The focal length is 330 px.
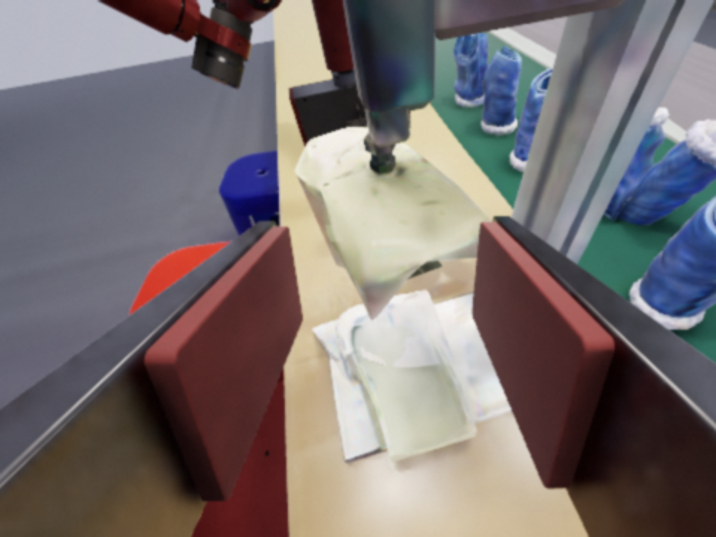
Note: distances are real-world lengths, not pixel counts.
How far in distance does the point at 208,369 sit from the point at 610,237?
0.566 metres

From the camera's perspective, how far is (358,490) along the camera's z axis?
31.1 cm

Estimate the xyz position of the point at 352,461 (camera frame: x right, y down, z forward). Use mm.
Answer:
(-3, 187, 325)

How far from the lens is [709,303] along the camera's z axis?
315mm

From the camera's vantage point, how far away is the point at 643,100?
153 mm

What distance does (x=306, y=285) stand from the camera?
48.6cm

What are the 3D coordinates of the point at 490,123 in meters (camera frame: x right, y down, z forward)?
(0.273, -0.299, 0.659)

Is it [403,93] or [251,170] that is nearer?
[403,93]

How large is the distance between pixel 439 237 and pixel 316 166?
0.097 m

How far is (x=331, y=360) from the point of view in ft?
1.277

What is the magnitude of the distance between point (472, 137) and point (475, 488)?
0.629 meters

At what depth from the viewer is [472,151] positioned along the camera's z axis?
64.9 cm

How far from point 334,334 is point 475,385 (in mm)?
161

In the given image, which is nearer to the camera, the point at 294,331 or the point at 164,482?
the point at 164,482

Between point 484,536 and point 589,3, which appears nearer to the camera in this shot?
point 589,3

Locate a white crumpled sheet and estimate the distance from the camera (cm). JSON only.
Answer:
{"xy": [412, 311], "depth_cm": 35.2}

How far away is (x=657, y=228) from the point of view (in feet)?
1.456

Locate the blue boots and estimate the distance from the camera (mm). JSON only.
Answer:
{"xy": [673, 188], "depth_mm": 389}

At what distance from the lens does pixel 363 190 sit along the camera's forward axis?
0.547 ft
